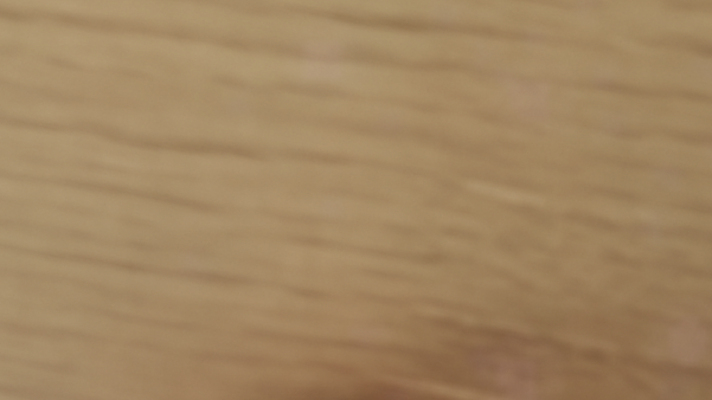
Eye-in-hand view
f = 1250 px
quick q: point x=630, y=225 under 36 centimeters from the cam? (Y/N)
Y

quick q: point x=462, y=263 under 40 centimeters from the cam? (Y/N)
Y

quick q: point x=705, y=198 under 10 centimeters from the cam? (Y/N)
N

